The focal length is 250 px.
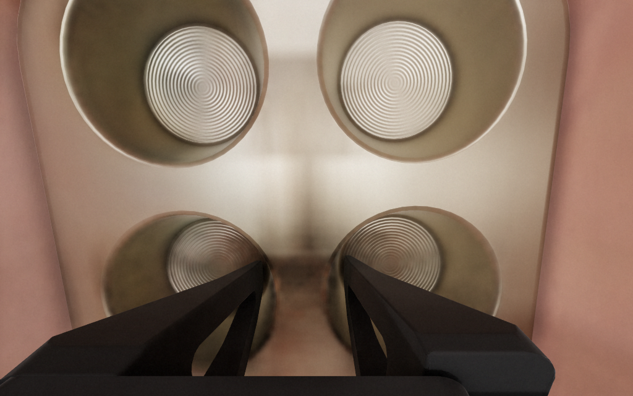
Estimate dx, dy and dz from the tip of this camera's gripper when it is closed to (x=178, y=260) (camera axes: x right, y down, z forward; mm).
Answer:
(-60, -4, 2)

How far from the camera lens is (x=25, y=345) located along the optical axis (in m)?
0.09

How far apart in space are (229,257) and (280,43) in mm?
93

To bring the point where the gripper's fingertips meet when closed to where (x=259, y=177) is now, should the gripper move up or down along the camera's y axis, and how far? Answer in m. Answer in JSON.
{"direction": "up", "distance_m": 0.041}

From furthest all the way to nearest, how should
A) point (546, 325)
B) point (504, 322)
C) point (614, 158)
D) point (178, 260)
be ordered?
point (178, 260) → point (546, 325) → point (614, 158) → point (504, 322)

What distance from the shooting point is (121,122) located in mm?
92

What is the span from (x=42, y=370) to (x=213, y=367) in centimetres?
5.8

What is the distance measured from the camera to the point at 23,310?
0.283ft

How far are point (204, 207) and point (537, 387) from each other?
0.09 m

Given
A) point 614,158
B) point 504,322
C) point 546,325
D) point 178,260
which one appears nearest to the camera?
point 504,322

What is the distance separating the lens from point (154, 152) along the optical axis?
0.300ft

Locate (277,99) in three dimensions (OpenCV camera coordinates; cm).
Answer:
(-1.3, -3.2, 8.1)

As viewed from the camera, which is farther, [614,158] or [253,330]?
[253,330]

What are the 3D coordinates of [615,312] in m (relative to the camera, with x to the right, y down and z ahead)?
(0.088, 0.034, 0.073)

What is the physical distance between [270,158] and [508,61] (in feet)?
0.28

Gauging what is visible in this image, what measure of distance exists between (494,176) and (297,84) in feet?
0.24

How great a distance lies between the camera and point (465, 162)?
0.09 metres

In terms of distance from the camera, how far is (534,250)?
0.09 metres

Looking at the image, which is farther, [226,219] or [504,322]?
[226,219]

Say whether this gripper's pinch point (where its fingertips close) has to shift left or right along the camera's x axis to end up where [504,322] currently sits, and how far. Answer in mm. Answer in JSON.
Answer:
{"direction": "right", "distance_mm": 39}

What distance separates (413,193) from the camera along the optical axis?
0.09 metres

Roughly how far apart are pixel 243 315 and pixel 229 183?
5.3 centimetres

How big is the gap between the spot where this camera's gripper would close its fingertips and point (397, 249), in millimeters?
46

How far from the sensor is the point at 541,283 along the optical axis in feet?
0.31

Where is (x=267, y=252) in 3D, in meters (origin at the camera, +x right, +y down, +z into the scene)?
(-0.018, 0.020, 0.090)

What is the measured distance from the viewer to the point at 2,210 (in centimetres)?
8.2
